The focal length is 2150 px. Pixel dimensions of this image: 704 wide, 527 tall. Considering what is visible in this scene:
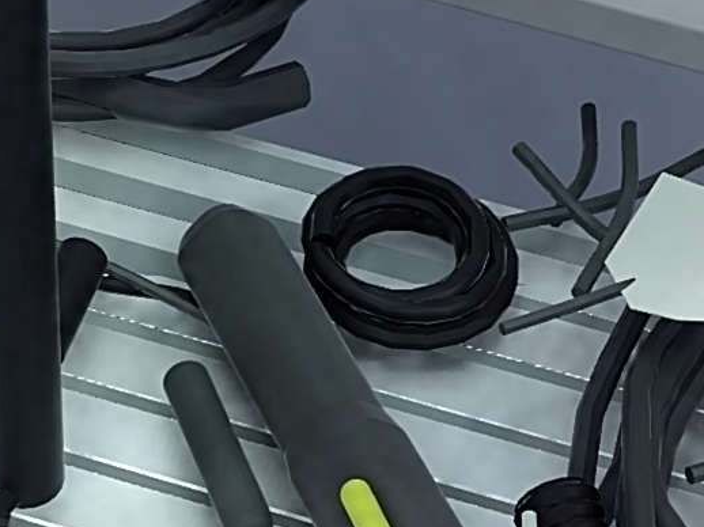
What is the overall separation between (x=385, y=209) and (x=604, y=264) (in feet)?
0.269

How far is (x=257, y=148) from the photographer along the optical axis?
80.2 cm

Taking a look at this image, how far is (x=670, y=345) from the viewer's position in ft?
2.294

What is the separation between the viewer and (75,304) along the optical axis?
2.310 ft

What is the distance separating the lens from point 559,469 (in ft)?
2.338

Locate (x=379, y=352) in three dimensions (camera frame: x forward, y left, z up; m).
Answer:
(0.739, -0.010, -0.031)

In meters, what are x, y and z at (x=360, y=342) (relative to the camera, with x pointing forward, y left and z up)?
(0.741, -0.003, -0.027)

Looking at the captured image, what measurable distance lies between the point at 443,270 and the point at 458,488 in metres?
0.096

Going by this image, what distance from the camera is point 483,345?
2.449ft

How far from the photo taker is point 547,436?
0.722 metres

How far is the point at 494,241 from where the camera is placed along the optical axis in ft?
2.445

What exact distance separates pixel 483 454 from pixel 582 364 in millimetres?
56

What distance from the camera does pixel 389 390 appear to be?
0.728 m

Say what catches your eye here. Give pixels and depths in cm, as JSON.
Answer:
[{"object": "dark grey cylindrical handle", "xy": [373, 474], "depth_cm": 65.0}]
